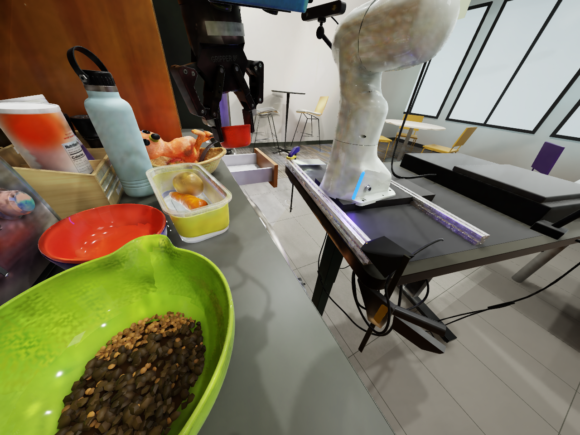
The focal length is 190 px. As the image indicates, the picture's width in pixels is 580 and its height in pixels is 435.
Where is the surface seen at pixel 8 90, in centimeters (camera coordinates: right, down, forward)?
(-64.7, -29.1, 42.7)

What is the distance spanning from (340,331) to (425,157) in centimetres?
98.0

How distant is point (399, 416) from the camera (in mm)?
789

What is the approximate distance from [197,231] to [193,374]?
21.0 centimetres

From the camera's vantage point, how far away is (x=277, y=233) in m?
1.718

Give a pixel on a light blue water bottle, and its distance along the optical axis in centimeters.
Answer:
(117, 118), 36.4 centimeters

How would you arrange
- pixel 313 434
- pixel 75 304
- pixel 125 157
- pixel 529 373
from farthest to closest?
1. pixel 529 373
2. pixel 125 157
3. pixel 75 304
4. pixel 313 434

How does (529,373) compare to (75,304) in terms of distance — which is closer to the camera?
(75,304)

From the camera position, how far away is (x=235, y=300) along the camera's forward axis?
26.0cm

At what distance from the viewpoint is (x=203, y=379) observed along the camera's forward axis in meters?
0.172

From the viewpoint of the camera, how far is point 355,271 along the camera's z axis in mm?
356

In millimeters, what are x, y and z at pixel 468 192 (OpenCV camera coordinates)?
(596, -84, 621)

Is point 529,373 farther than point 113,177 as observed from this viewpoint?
Yes

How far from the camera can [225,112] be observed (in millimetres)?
1170

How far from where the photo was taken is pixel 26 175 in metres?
0.308

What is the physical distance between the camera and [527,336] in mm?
1111

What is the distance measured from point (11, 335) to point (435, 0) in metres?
0.594

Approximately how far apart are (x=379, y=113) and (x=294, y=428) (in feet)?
1.658
